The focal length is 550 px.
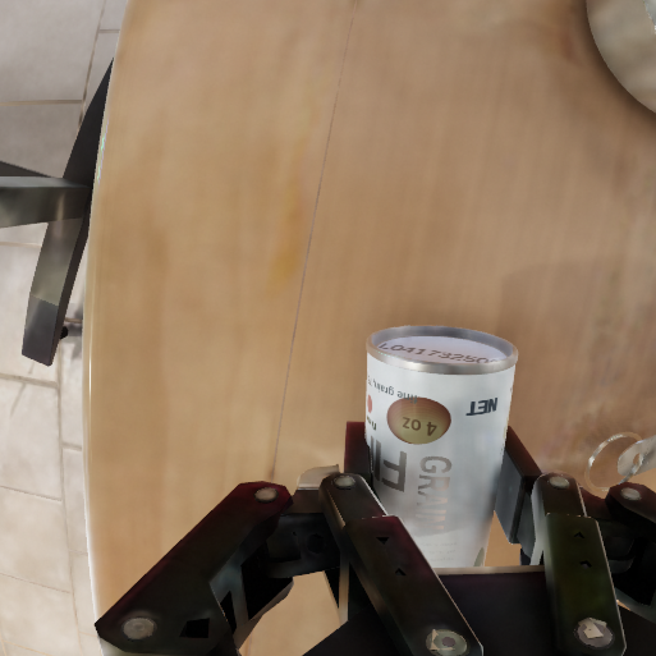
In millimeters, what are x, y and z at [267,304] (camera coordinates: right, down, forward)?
(-22, -9, 197)

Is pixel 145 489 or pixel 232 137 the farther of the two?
pixel 145 489

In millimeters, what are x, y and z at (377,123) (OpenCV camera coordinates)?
(17, -72, 183)

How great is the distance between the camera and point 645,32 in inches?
5.37

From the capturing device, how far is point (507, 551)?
0.218 m

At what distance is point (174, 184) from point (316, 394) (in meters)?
0.094

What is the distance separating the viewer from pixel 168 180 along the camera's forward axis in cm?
18.8

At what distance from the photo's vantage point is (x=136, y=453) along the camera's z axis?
21.1 centimetres

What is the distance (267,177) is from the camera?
0.615ft

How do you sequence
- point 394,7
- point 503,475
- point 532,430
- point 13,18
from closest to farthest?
point 503,475 < point 394,7 < point 532,430 < point 13,18

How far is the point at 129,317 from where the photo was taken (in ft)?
0.653

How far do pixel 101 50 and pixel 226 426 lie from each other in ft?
3.565

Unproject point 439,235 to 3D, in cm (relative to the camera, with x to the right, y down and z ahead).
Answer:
(3.9, -3.3, 19.1)

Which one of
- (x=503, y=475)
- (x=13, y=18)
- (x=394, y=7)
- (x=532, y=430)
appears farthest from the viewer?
(x=13, y=18)

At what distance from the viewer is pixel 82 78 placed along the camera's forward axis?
996mm

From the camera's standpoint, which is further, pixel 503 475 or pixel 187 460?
pixel 187 460

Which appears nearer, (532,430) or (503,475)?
(503,475)

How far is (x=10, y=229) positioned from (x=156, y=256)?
1.101m

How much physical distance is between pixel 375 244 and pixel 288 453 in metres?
0.087

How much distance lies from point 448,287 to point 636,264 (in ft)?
0.253

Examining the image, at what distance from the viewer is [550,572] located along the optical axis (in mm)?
86

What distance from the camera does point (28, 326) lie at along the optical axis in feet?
3.164

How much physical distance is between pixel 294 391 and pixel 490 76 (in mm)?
138
